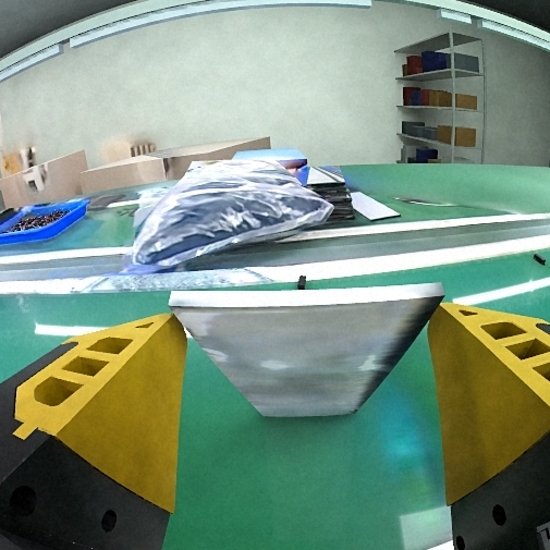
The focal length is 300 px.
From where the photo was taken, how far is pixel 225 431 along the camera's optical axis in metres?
0.235

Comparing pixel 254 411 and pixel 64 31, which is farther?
pixel 64 31

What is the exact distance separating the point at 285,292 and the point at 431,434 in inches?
8.64

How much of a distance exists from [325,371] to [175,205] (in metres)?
0.458

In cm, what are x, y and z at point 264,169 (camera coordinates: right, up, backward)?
(-2.6, 24.3, -67.2)

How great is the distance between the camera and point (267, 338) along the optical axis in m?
0.099

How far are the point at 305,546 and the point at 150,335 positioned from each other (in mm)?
186

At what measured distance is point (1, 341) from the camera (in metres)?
0.323

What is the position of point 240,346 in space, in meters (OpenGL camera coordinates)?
(-0.012, -0.026, -0.106)

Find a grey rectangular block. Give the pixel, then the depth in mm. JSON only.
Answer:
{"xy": [363, 328], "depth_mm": 92}

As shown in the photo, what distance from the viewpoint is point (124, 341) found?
3.00 inches

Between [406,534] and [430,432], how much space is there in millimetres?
91

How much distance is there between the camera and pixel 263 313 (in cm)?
8.4

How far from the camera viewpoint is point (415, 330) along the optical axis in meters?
0.094

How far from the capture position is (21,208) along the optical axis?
0.845m

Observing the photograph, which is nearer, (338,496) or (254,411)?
(338,496)

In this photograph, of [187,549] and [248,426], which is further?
[248,426]

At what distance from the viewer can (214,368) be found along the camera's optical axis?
0.301 meters
